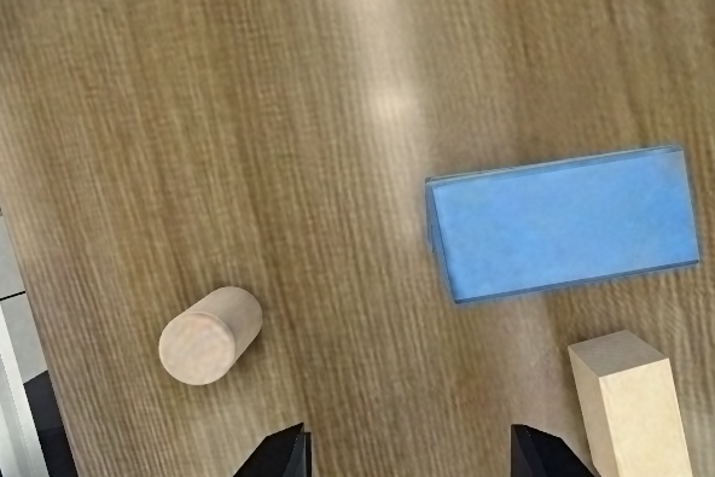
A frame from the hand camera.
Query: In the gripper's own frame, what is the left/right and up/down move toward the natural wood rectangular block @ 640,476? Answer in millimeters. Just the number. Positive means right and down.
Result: [+94, +48]
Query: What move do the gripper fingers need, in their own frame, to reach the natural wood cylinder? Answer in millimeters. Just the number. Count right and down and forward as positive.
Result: [-75, -19, +48]
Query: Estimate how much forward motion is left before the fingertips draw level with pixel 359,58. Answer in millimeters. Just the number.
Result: 82
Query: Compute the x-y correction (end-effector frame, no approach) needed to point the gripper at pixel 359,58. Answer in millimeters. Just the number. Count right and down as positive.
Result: [-23, -126]
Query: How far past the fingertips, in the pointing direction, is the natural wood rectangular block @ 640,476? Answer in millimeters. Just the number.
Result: 54
